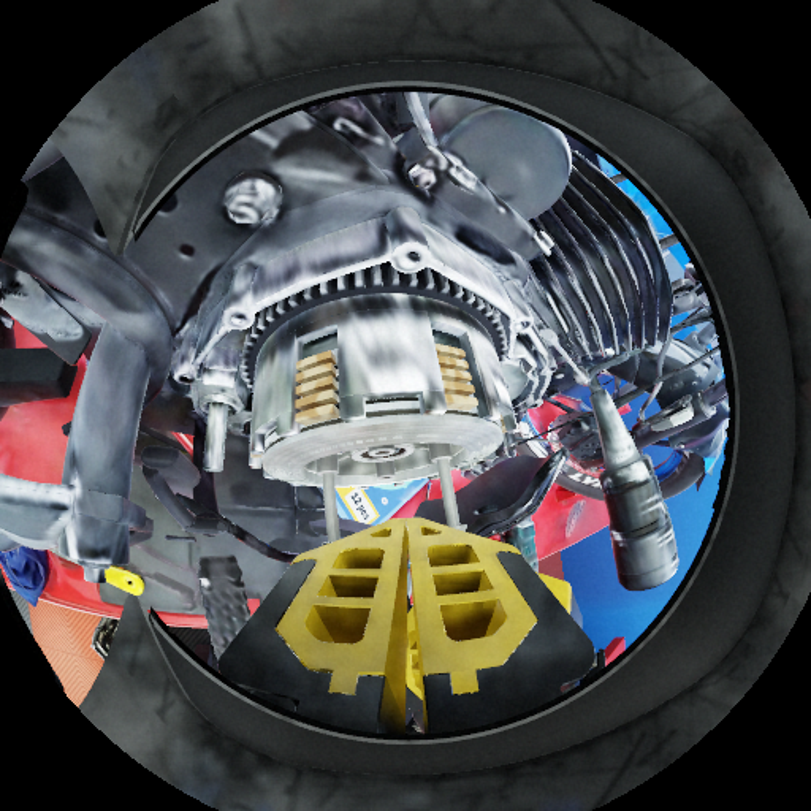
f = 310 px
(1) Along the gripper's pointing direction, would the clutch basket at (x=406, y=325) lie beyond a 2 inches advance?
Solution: No
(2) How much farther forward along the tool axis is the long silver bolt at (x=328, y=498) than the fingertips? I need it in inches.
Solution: 1.2 inches
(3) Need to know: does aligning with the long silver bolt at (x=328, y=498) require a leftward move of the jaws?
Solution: Yes
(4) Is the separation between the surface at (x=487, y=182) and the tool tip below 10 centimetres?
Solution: No
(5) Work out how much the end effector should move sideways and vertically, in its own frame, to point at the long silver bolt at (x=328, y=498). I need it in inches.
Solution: 1.3 inches left, 0.5 inches down
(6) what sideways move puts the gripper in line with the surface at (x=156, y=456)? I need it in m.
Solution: 0.144 metres left
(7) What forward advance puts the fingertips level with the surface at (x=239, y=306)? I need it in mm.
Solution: 32 millimetres
